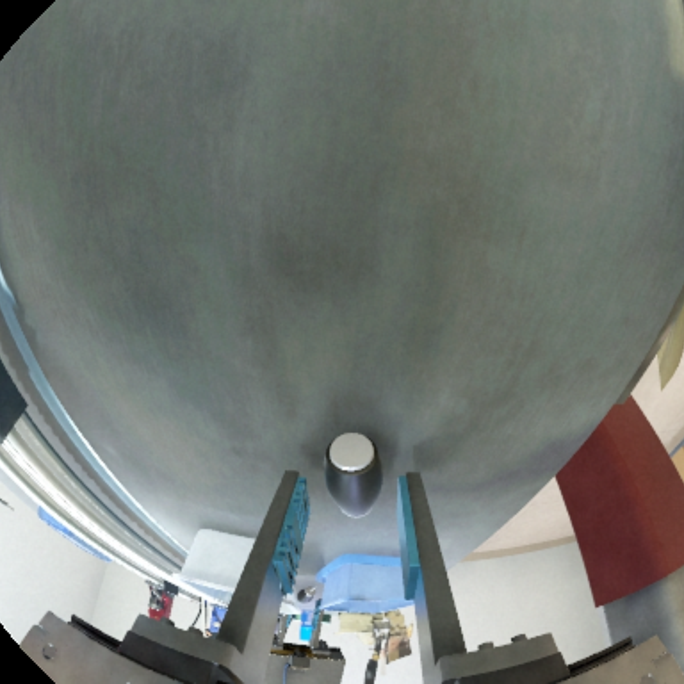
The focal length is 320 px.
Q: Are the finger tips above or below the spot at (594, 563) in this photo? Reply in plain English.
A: In the photo, the finger tips are above the spot at (594, 563).
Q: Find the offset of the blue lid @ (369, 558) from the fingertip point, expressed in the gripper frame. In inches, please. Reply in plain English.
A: The gripper-frame move from the fingertips to the blue lid @ (369, 558) is 0.3 inches to the right, 5.3 inches down and 2.7 inches forward.
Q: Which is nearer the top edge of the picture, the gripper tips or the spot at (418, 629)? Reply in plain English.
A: The gripper tips are nearer the top of the picture than the spot at (418, 629).
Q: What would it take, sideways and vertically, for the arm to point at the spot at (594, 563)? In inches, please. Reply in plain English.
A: To aim the arm at the spot at (594, 563), jog it 12.0 inches to the right and 10.2 inches down.
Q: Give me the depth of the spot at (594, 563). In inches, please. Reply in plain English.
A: The camera is separated from the spot at (594, 563) by 11.0 inches.
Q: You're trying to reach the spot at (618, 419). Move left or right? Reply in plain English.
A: With respect to the fingers, the spot at (618, 419) is located on the right.
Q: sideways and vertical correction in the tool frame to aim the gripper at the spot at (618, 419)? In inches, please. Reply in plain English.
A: Aligning the claw with the spot at (618, 419) in gripper coordinates takes 14.4 inches to the right and 4.0 inches down.
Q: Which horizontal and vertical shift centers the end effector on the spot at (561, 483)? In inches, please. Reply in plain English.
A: You point straight at the spot at (561, 483) after moving 11.9 inches to the right and 8.4 inches down.
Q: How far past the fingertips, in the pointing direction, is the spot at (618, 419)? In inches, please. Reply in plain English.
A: Ignoring sideways offset, the spot at (618, 419) is ahead of the fingertips along the gripper's axis by 8.5 inches.
